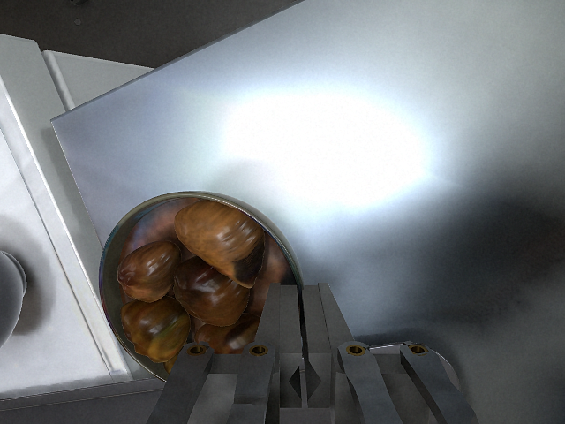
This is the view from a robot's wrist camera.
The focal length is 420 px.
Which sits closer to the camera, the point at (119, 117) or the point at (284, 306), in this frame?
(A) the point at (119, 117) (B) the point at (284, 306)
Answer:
B
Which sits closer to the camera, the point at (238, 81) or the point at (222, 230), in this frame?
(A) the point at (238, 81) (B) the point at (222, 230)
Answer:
B
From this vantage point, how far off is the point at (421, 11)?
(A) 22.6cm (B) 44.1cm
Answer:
A
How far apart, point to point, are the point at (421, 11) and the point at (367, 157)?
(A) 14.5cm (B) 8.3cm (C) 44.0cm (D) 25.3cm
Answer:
B
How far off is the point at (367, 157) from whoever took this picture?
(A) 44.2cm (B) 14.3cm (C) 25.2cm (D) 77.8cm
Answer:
C
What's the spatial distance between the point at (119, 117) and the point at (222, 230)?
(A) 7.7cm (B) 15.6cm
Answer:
B
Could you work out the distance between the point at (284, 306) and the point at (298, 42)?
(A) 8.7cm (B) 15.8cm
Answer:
B
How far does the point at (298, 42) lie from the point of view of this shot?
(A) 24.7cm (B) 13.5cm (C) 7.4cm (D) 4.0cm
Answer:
A
